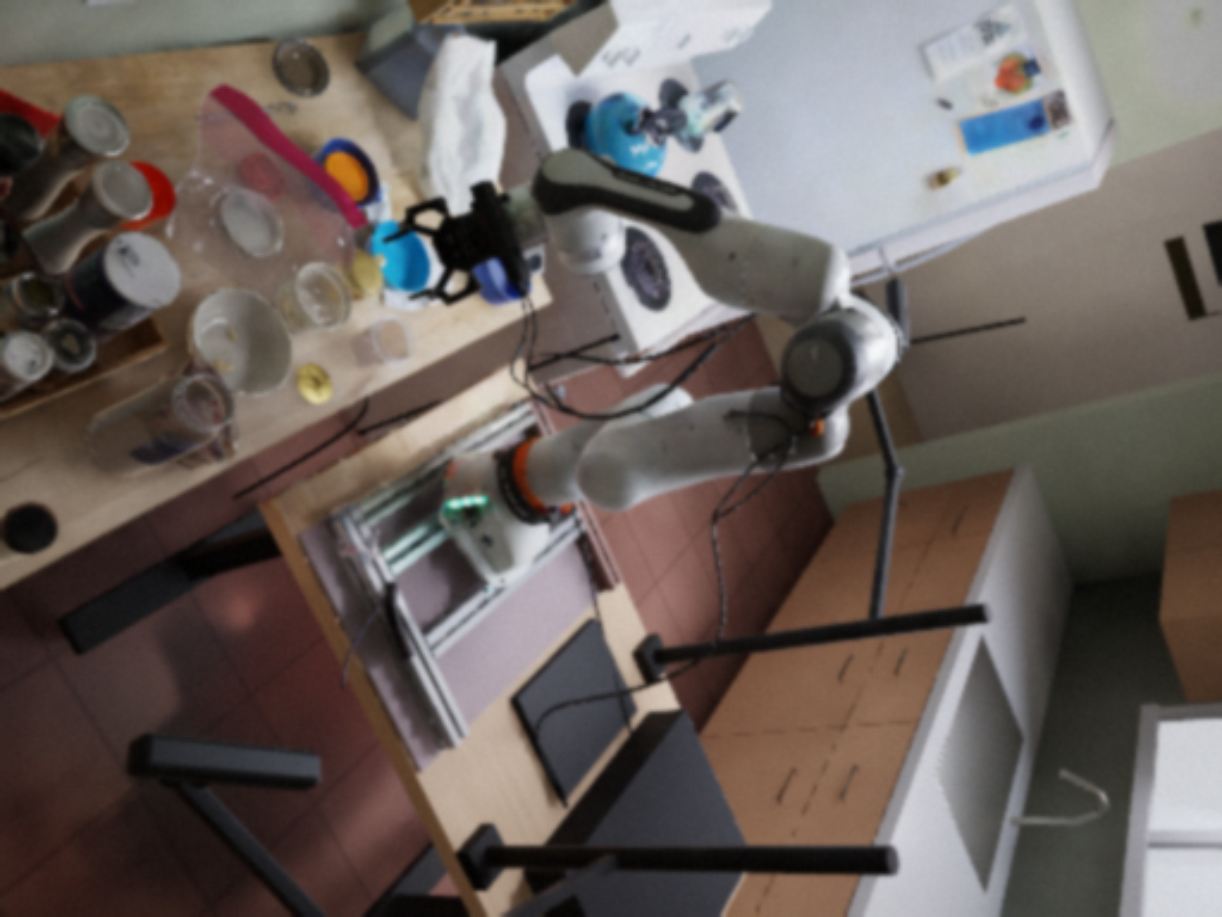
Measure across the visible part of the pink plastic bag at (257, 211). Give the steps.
True size ≈ 19.8 cm
Endpoints: (219, 271), (300, 148)
Size in the image = √((300 − 219)² + (271 − 148)²) = 147 px
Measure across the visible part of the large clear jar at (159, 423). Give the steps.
True size ≈ 8.0 cm
Endpoints: (143, 391), (177, 458)
Size in the image = √((177 − 143)² + (458 − 391)²) = 75 px
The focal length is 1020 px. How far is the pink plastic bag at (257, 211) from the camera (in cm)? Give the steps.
Distance from the camera = focal length × true size ÷ size in the image = 1020 × 19.8 ÷ 147 = 137.4 cm
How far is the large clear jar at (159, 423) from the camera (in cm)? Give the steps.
Distance from the camera = focal length × true size ÷ size in the image = 1020 × 8.0 ÷ 75 = 108.8 cm
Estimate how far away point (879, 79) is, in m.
2.610
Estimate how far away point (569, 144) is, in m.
2.083
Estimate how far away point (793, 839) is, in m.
2.656
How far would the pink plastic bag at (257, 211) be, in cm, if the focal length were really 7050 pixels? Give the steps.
Distance from the camera = focal length × true size ÷ size in the image = 7050 × 19.8 ÷ 147 = 949.6 cm
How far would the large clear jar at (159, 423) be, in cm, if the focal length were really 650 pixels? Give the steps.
Distance from the camera = focal length × true size ÷ size in the image = 650 × 8.0 ÷ 75 = 69.3 cm
